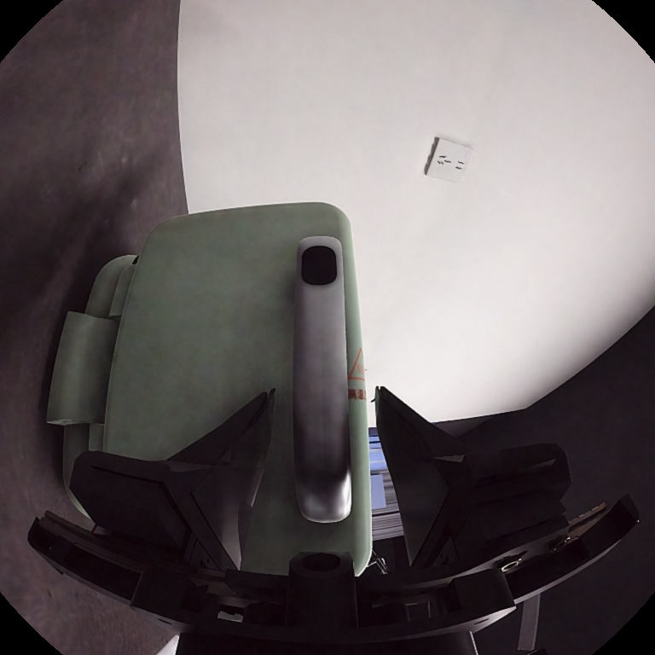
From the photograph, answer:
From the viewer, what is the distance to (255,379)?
148 mm

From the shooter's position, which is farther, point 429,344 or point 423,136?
point 429,344

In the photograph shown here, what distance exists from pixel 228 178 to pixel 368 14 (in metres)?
0.383

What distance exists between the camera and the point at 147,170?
0.300 metres

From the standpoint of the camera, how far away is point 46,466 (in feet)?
0.446

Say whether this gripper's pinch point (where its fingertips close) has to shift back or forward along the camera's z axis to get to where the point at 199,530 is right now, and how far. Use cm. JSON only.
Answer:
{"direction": "back", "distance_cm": 7.1}

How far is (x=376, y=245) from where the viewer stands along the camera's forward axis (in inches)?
24.98

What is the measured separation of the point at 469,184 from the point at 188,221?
552mm

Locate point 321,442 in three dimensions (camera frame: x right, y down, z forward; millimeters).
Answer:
(-2, 42, 101)

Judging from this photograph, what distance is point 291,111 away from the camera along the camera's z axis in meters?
0.382

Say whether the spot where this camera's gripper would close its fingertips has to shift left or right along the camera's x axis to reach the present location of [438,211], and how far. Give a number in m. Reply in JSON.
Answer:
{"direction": "right", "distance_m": 0.242}

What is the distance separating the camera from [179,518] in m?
0.047

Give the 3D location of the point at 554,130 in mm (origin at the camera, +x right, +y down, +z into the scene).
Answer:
(473, -411, 370)

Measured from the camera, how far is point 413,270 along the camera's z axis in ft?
2.317

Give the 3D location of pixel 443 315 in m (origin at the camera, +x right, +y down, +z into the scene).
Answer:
(0.366, -0.039, 0.868)

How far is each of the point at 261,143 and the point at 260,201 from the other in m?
0.122

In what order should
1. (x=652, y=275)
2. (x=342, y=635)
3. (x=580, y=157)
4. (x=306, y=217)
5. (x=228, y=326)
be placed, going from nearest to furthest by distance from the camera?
(x=342, y=635)
(x=228, y=326)
(x=306, y=217)
(x=580, y=157)
(x=652, y=275)

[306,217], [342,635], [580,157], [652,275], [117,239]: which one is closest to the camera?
[342,635]

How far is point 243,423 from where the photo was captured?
0.091m

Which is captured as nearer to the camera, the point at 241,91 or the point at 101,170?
the point at 101,170

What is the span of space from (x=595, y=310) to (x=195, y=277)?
1.509 metres

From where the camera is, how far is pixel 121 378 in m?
0.148

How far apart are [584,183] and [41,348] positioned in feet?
3.281

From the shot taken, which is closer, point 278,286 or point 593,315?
point 278,286

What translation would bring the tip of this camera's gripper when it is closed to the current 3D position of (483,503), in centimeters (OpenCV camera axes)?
(3.1, 0.1, -8.2)

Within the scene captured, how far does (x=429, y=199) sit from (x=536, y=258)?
0.428 metres

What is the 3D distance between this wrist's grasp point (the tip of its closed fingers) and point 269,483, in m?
0.052
